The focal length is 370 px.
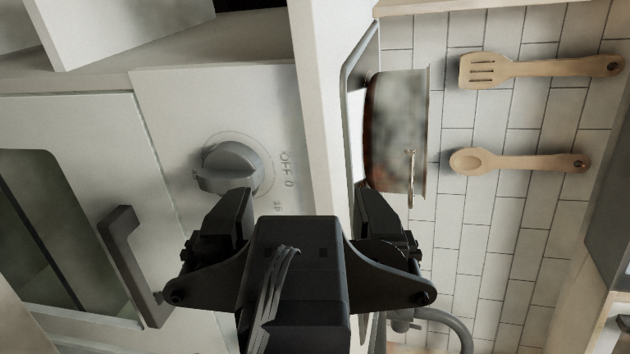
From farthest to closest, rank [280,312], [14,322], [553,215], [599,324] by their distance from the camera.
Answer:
[553,215]
[599,324]
[14,322]
[280,312]

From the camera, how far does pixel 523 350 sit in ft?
2.081

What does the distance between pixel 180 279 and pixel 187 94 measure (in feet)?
0.437

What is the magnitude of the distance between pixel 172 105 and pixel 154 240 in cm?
13.2

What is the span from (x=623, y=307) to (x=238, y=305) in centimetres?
51.6

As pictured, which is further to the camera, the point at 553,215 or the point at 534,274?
the point at 534,274

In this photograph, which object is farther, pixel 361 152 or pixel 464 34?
pixel 464 34

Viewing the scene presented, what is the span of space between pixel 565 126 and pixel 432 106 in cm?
15.1

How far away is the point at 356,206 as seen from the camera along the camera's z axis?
0.178 metres

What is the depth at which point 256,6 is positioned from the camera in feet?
3.785

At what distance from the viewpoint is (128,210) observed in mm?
295

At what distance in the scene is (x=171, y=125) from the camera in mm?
247

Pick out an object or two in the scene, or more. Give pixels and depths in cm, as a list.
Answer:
- wooden spoon (467, 159): 46.5 cm
- tap spout (467, 338): 58.9 cm
- wooden slotted spatula (490, 79): 40.6 cm
- silver pot (406, 106): 29.3 cm

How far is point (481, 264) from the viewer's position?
0.566 meters

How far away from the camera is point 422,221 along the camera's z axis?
553 mm

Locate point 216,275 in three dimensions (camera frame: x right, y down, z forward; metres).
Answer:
(-0.035, 0.035, 0.134)

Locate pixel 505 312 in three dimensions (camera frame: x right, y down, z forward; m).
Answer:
(0.306, 0.218, 0.602)

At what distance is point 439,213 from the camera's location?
538 mm
